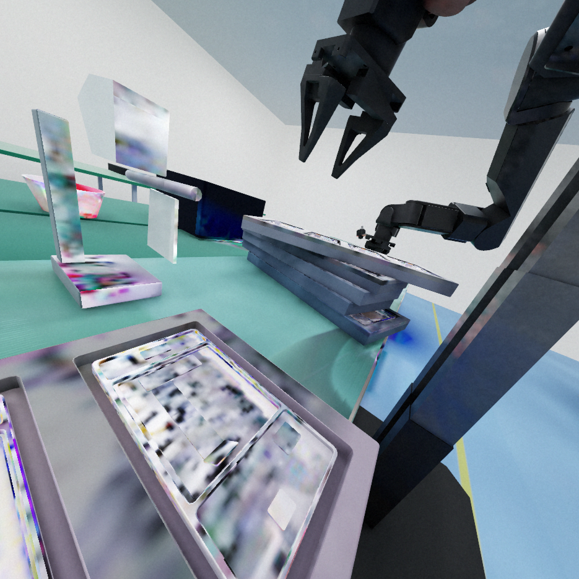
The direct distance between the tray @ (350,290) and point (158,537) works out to 365 millimeters.
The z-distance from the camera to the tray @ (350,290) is 383 millimeters.
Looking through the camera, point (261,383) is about 156 millimeters away.
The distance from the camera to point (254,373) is 159 millimeters.
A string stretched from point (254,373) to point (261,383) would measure 9 millimeters.
